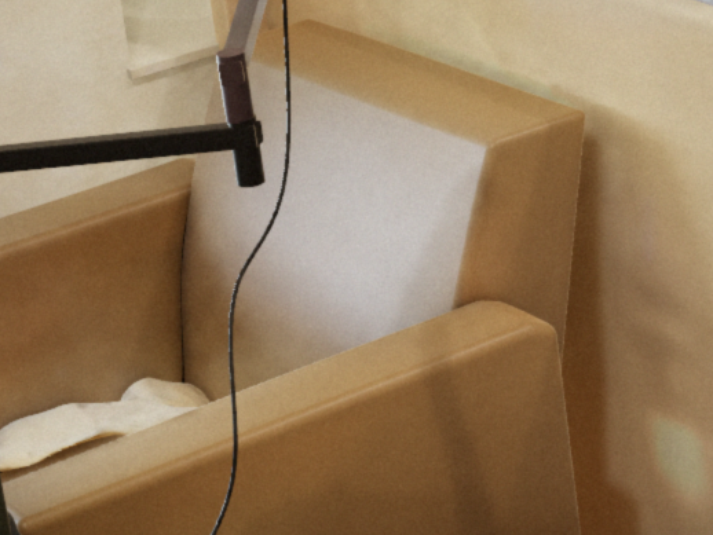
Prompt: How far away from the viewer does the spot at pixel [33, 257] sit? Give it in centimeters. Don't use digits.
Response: Three hundred sixty-seven centimetres.

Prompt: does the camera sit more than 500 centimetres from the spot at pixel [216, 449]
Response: No.

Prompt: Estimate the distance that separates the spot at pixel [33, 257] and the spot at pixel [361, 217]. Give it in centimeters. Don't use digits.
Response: Forty-five centimetres.

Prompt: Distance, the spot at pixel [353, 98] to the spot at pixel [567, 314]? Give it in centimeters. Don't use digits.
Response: Thirty-four centimetres.

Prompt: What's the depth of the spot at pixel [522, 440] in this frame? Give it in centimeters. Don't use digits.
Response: Three hundred twenty-six centimetres.

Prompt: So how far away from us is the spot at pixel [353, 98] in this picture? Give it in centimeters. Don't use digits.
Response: Three hundred forty-nine centimetres.

